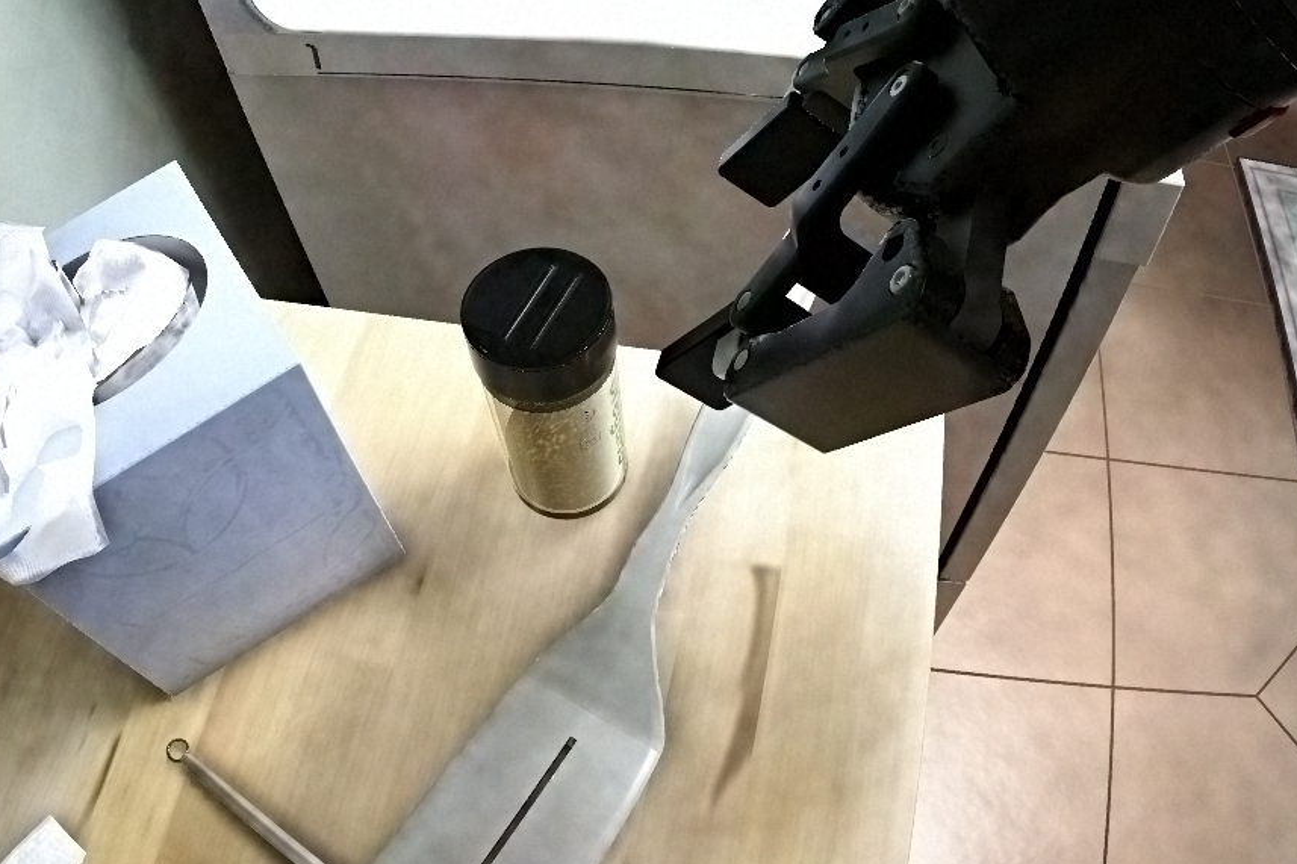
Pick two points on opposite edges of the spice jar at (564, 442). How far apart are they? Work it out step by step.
Actual size ≈ 4.5 cm
Edges: (504, 455), (625, 430)
Size in pixels = √((625 - 504)² + (455 - 430)²) = 124 px
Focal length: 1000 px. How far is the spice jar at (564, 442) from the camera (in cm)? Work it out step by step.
Distance from the camera = focal length · actual size / size in pixels = 1000 · 4.5 / 124 = 36.3 cm
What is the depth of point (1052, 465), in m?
1.364
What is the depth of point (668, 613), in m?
0.357
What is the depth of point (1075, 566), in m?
1.263
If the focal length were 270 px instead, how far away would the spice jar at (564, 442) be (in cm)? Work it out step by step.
Distance from the camera = focal length · actual size / size in pixels = 270 · 4.5 / 124 = 9.8 cm
